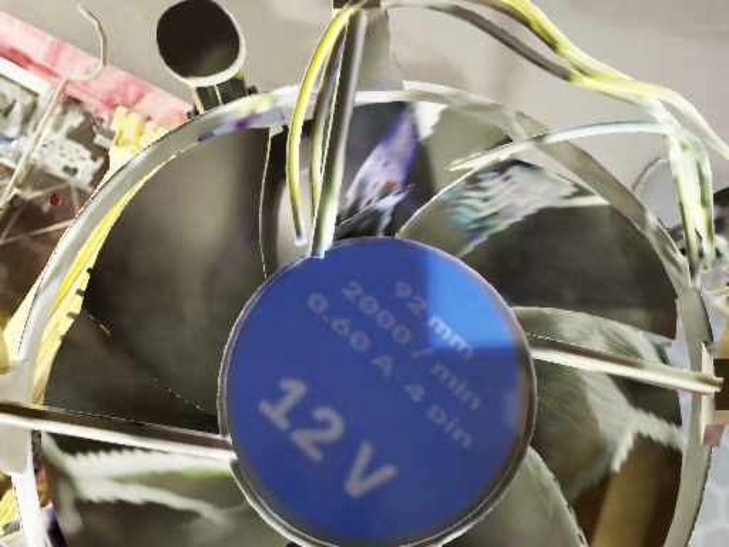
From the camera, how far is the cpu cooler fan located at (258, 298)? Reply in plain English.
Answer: Looks like 3.4 in.
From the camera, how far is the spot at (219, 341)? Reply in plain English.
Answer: Looks like 3.9 in.
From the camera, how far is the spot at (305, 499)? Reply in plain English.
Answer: Looks like 3.2 in.
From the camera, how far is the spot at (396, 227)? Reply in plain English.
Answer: Looks like 3.7 in.
